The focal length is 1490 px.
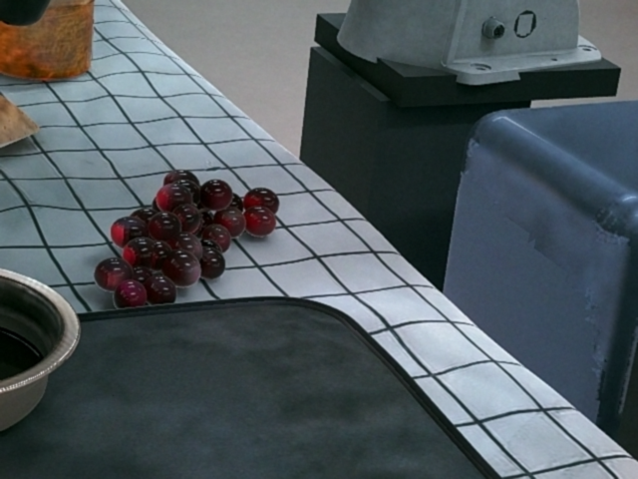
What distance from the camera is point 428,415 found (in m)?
0.72

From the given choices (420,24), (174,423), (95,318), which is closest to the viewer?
(174,423)

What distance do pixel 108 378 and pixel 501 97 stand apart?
0.57 meters

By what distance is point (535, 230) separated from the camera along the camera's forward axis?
104.8cm

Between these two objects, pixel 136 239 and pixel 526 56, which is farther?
pixel 526 56

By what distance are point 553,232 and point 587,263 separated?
0.134 ft

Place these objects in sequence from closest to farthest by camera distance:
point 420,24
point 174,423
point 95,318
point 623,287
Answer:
point 174,423
point 95,318
point 623,287
point 420,24

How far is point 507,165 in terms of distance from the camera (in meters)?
1.07

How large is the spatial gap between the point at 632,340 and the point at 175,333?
1.220 ft

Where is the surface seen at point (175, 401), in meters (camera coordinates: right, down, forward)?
(-0.068, 0.077, 0.711)

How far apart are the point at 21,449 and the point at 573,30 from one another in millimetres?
731

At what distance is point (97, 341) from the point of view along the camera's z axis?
0.76 meters

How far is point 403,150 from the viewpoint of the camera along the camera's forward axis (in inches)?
47.36

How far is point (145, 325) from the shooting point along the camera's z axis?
77.7 cm

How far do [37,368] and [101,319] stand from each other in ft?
0.43

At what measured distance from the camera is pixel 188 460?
66.6cm

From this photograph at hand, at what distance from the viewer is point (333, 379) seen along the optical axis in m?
0.74

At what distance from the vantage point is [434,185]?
1.23m

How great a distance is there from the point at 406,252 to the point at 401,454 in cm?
56.7

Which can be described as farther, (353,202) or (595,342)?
(353,202)

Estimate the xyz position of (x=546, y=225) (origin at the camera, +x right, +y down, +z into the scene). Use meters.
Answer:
(0.158, -0.010, 1.036)

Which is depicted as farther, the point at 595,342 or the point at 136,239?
the point at 595,342

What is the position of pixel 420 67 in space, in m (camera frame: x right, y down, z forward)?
(0.080, -0.136, 1.183)
